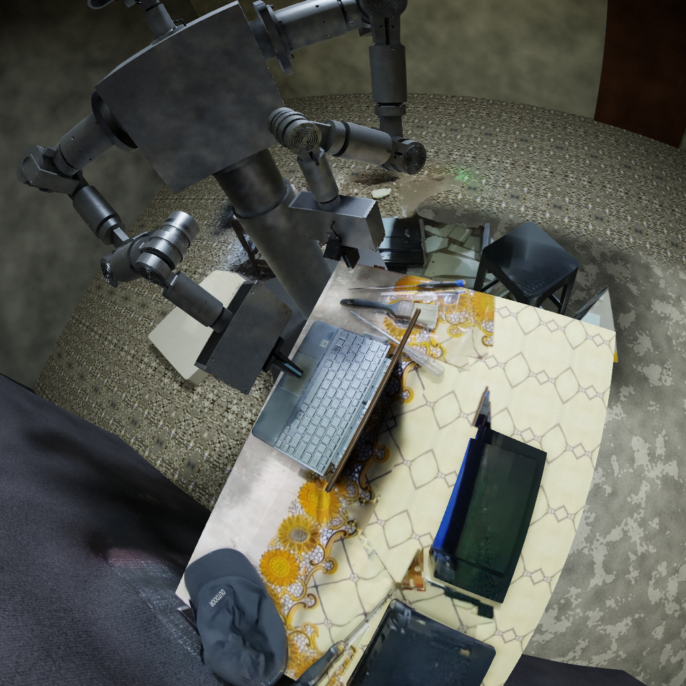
Estimate depth: the clear handled screwdriver near (439, 371).
approx. 603 mm

Estimate depth: the spot at pixel (528, 503).
approx. 466 mm

Estimate depth: the paintbrush near (429, 321).
approx. 663 mm

Estimate depth: the dark grey cap near (233, 628).
approx. 468 mm

Estimate depth: the spot at pixel (293, 338).
approx. 1326 mm

